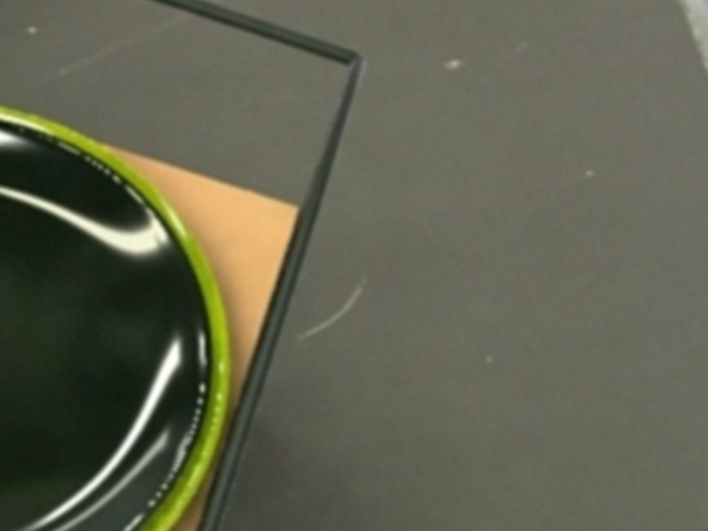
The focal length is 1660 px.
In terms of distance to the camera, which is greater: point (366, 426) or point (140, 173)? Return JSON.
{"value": "point (366, 426)"}
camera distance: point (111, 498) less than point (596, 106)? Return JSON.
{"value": true}
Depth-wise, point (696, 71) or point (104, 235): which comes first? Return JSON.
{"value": "point (104, 235)"}
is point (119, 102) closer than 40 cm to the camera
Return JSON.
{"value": false}
